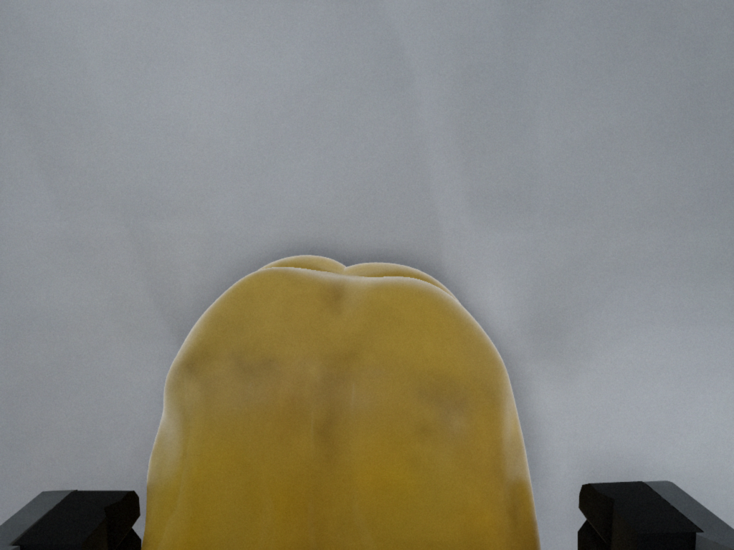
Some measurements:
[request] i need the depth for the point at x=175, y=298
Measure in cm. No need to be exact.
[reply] 12
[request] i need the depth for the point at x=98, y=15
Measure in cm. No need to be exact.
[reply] 10
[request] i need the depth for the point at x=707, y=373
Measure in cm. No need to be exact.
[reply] 12
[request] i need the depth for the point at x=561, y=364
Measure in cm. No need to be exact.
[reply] 12
